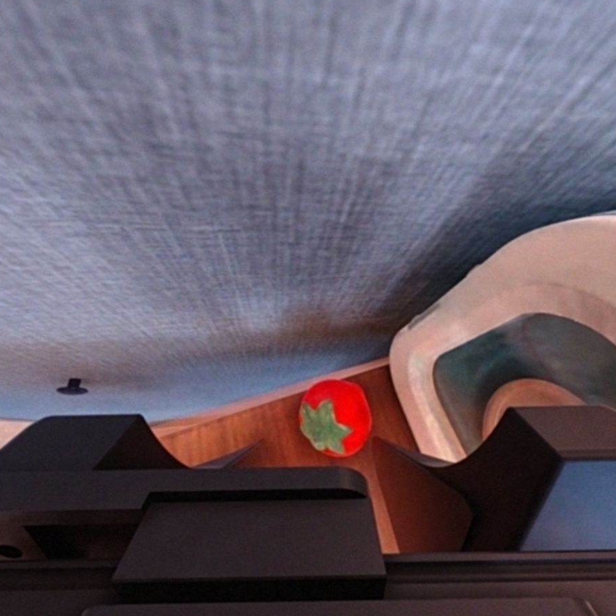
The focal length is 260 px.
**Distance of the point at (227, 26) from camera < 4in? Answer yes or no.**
Yes.

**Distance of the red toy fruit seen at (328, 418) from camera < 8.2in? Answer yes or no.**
Yes.

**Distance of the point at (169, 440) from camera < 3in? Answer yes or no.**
No.

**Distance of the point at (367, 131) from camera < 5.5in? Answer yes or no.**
Yes.

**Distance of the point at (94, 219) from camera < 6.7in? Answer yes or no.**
Yes.

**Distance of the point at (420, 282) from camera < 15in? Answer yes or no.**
Yes.

